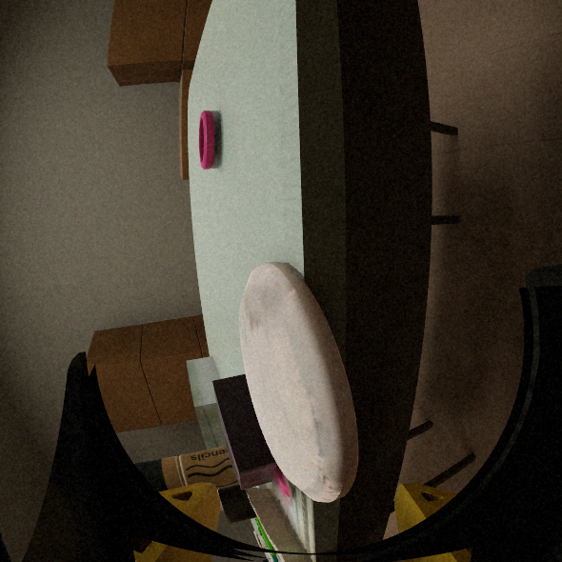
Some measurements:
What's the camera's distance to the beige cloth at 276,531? ~224 mm.
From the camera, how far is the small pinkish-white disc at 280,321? ~109 mm.
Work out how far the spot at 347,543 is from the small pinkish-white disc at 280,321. ~277 mm.
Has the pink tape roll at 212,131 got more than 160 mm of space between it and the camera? Yes.
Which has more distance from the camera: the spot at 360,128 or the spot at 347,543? The spot at 347,543.
